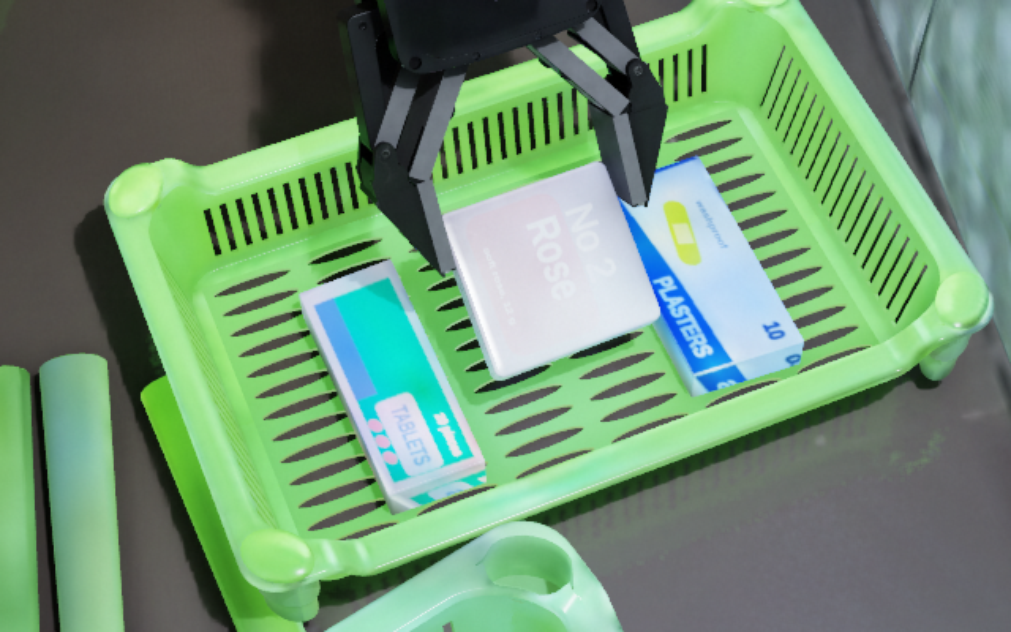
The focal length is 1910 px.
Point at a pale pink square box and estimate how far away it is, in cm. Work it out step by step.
Pixel: (541, 288)
Edges: (463, 301), (633, 237)
Span in pixels = sqrt((633 - 463)^2 + (301 - 237)^2) = 182 px
True span ≈ 7.2 cm
Distance from the camera = focal length * true span / span in pixels = 1910 * 7.2 / 182 = 75.6 cm
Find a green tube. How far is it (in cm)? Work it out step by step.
Pixel: (68, 386)
Edges: (49, 495), (115, 491)
Span in pixels = sqrt((115 - 49)^2 + (495 - 491)^2) = 66 px
True span ≈ 2.5 cm
Distance from the camera = focal length * true span / span in pixels = 1910 * 2.5 / 66 = 72.3 cm
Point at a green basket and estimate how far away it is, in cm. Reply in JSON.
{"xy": [176, 289], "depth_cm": 75.8}
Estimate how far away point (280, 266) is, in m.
0.80
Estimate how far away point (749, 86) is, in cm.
83.8
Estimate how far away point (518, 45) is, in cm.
68.2
